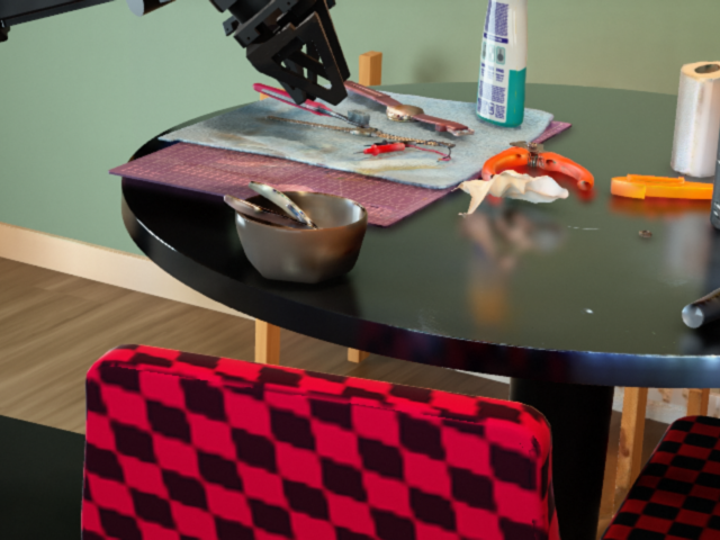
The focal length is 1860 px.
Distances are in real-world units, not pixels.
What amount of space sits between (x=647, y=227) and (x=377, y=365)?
5.632 ft

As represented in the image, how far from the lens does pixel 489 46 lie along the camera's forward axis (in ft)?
6.473

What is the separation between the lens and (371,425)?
120.5 cm

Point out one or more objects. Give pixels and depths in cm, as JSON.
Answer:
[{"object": "orange-handled clippers", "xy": [554, 162], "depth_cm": 184.9}, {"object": "pink handled toothbrush", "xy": [361, 117], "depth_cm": 179.5}, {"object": "burgundy strap round watch", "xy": [393, 105], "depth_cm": 201.7}]

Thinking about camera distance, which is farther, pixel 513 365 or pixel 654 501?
pixel 654 501

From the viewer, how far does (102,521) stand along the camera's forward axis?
1315 mm

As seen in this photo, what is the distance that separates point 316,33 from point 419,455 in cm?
47.0

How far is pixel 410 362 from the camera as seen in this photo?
3.398 meters

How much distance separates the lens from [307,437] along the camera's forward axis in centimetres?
122.4

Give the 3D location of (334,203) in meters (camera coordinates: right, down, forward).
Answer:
(-0.021, -0.056, 1.563)

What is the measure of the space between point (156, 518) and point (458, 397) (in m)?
0.241

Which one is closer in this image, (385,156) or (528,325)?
(528,325)

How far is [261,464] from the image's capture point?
124.4cm

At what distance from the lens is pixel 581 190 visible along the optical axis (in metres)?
1.797

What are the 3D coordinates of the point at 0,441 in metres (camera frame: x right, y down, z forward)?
(-0.465, 0.222, 2.413)

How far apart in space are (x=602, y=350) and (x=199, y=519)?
0.331 m

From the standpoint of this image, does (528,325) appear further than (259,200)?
No

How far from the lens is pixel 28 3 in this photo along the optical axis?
1574 mm
